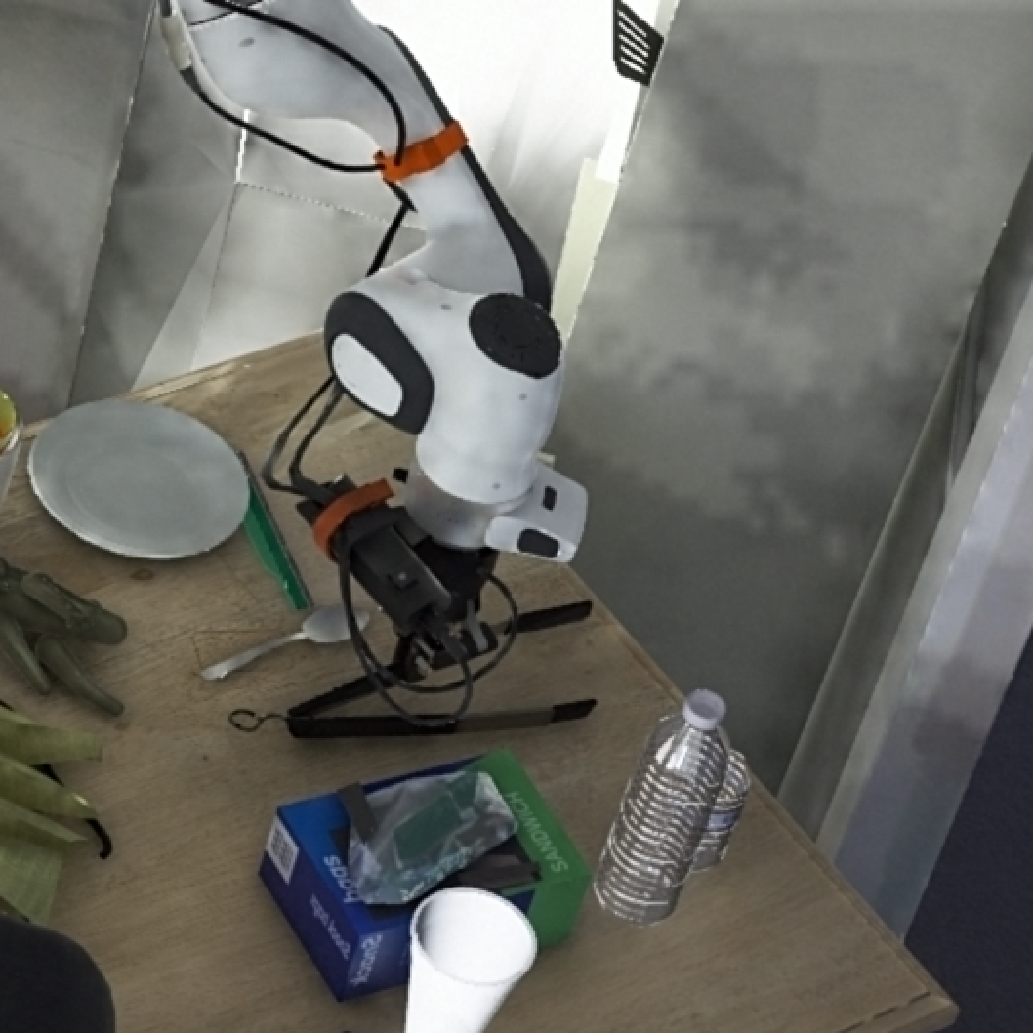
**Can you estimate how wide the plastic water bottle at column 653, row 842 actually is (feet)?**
0.2ft

